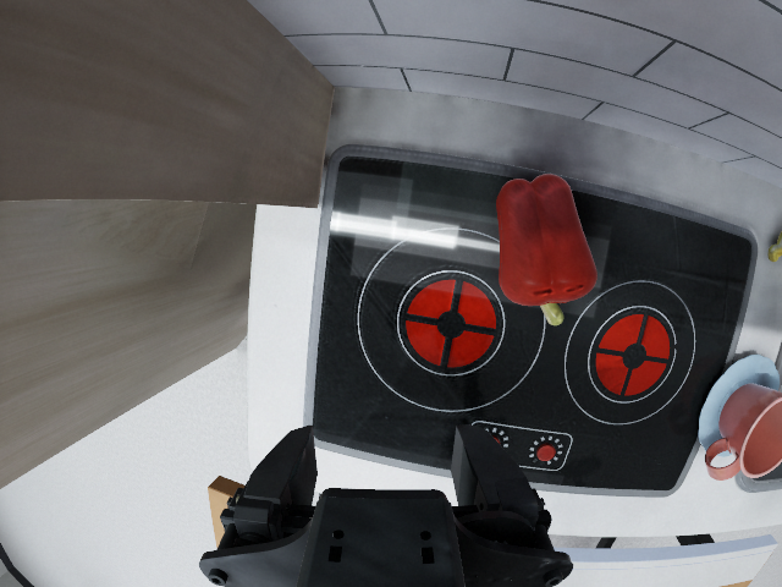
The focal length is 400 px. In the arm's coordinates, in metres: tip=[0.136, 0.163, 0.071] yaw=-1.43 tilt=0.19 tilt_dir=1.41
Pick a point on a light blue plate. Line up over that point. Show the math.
Light blue plate: at (732, 378)
Going straight down, the gripper lands at: (414, 372)
Gap right in the image: about 0.213 m
Gap up in the image: about -0.001 m
Image right, in the arm's axes = (cos(yaw), sin(yaw)) = (cos(-1.43), sin(-1.43)) = (0.140, -0.990)
Image up, in the arm's axes = (-sin(yaw), cos(yaw)) = (0.990, 0.140)
Move = gap right * image right + gap up * image up = 0.213 * (0.140, -0.990) + (-0.001) * (0.990, 0.140) = (0.029, -0.211) m
New position = tip + move = (0.136, 0.163) + (0.029, -0.211) = (0.165, -0.048) m
Distance to move = sqrt(0.029^2 + (-0.211)^2) = 0.213 m
Lined up before the move (within 0.02 m)? 0.213 >= 0.02, so no
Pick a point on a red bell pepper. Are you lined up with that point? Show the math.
Red bell pepper: at (543, 208)
Going straight down, the gripper lands at: (414, 372)
Gap right in the image: about 0.061 m
Gap up in the image: about 0.094 m
Image right, in the arm's axes = (cos(yaw), sin(yaw)) = (cos(-1.43), sin(-1.43)) = (0.140, -0.990)
Image up, in the arm's axes = (-sin(yaw), cos(yaw)) = (0.990, 0.140)
Move = gap right * image right + gap up * image up = 0.061 * (0.140, -0.990) + 0.094 * (0.990, 0.140) = (0.102, -0.047) m
New position = tip + move = (0.136, 0.163) + (0.102, -0.047) = (0.238, 0.116) m
Distance to move = sqrt(0.102^2 + (-0.047)^2) = 0.112 m
Lined up (within 0.02 m)? 0.112 >= 0.02, so no
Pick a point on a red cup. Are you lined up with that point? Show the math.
Red cup: at (739, 429)
Going straight down, the gripper lands at: (414, 372)
Gap right in the image: about 0.206 m
Gap up in the image: about -0.024 m
Image right, in the arm's axes = (cos(yaw), sin(yaw)) = (cos(-1.43), sin(-1.43)) = (0.140, -0.990)
Image up, in the arm's axes = (-sin(yaw), cos(yaw)) = (0.990, 0.140)
Move = gap right * image right + gap up * image up = 0.206 * (0.140, -0.990) + (-0.024) * (0.990, 0.140) = (0.005, -0.207) m
New position = tip + move = (0.136, 0.163) + (0.005, -0.207) = (0.141, -0.044) m
Distance to move = sqrt(0.005^2 + (-0.207)^2) = 0.207 m
Lined up (within 0.02 m)? 0.207 >= 0.02, so no
